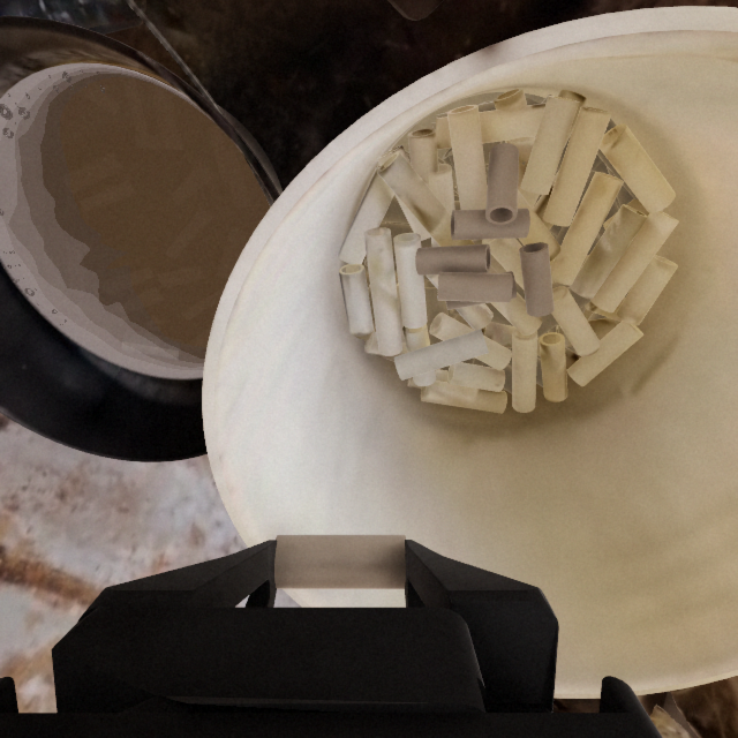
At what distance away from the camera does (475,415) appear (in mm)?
411

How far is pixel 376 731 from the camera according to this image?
0.233ft

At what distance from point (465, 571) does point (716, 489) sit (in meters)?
0.22

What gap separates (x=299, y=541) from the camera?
172 millimetres

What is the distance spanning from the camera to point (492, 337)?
383 millimetres

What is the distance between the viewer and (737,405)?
10.89 inches

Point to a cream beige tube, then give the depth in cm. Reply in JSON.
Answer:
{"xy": [464, 153], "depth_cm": 29.6}

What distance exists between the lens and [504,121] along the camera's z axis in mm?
302

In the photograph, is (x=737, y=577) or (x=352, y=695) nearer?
(x=352, y=695)

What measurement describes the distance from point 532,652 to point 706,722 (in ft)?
1.40

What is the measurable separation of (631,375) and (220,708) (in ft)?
1.17

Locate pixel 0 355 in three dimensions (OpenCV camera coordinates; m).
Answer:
(-0.245, -0.009, 0.350)

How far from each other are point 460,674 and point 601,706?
2.3 cm

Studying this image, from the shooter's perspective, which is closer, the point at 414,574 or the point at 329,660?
the point at 329,660

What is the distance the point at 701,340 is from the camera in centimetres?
31.6

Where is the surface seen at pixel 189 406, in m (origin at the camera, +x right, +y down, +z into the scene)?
(-0.136, 0.028, 0.398)

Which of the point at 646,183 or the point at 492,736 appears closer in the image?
the point at 492,736

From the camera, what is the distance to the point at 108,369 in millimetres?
409
